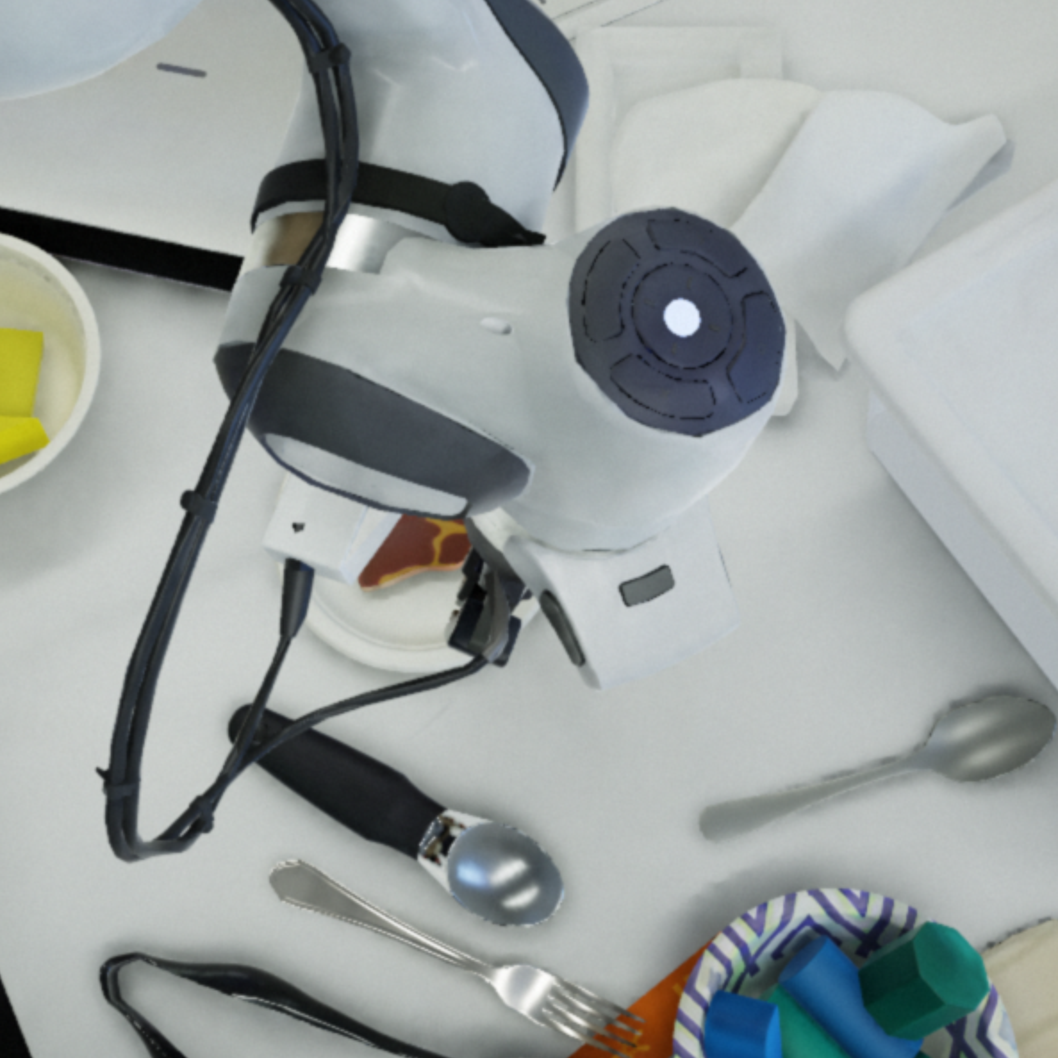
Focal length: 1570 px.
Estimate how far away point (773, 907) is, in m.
0.720
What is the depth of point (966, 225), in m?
0.869
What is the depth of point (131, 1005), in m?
0.755
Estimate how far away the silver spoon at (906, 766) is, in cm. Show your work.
Actual size ≈ 17.8 cm
Edge pixels: (703, 834), (1055, 717)
Size in pixels = sqrt((1055 - 703)^2 + (834 - 717)^2) = 371 px
Distance = focal length * actual size / size in pixels = 1570 * 17.8 / 371 = 75.3 cm
